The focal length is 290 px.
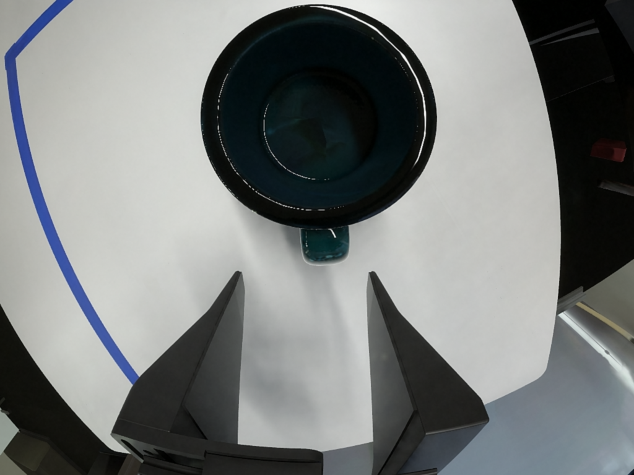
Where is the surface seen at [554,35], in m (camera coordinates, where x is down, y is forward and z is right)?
(-0.342, 0.297, 0.402)

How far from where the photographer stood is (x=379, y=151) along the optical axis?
0.557 feet

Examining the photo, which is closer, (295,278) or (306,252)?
(306,252)

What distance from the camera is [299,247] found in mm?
233

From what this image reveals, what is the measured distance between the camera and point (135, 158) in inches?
8.23

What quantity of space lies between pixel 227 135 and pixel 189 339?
88mm

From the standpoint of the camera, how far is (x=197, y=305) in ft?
0.826

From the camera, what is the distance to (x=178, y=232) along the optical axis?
23.0cm

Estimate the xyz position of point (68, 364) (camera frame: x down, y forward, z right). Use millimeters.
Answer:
(186, 294, -364)

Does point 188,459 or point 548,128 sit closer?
point 188,459

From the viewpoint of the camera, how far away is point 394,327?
97 millimetres

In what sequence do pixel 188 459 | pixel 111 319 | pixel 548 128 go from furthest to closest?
pixel 111 319 > pixel 548 128 > pixel 188 459

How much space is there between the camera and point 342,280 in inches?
9.51

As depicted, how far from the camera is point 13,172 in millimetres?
208

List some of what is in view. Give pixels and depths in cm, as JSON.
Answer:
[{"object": "dark green cup", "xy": [298, 100], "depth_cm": 18.5}]

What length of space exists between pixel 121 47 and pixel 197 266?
209mm

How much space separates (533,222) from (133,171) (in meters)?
0.361

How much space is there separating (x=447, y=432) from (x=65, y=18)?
0.410 metres
